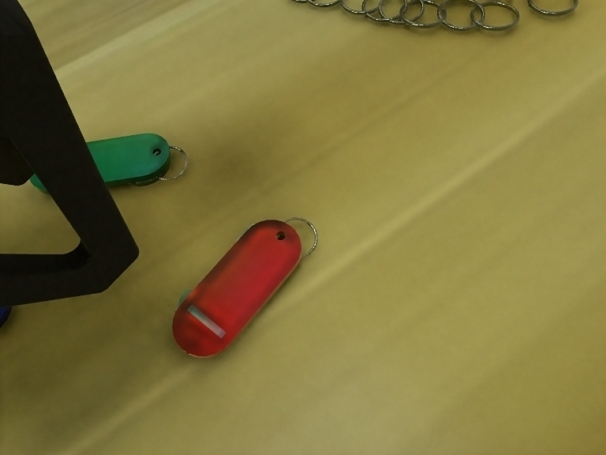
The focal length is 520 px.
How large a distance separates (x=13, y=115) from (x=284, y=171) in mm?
144

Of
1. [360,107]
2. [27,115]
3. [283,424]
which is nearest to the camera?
[27,115]

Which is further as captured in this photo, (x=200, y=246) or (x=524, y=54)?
(x=524, y=54)

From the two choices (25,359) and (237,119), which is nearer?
(25,359)

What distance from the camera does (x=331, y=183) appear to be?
0.208m

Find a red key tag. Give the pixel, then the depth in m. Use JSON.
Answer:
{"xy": [192, 325], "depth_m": 0.178}

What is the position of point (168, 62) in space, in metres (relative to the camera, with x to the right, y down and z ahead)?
(-0.065, -0.079, 0.250)

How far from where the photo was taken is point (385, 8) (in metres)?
0.256

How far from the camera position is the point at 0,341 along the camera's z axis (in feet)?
0.613

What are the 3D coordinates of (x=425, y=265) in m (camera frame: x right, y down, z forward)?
(0.044, 0.014, 0.187)

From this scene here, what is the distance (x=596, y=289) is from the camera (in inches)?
7.00

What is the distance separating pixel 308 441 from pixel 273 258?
0.062 meters

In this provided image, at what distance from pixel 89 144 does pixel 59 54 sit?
0.071 meters

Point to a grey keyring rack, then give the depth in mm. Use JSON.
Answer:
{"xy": [457, 28], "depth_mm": 241}

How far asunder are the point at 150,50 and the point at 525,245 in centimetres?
19.3

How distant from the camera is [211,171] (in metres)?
0.216

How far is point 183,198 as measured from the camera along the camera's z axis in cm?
21.1

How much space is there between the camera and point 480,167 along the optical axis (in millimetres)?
206

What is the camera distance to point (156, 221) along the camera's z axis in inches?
8.12
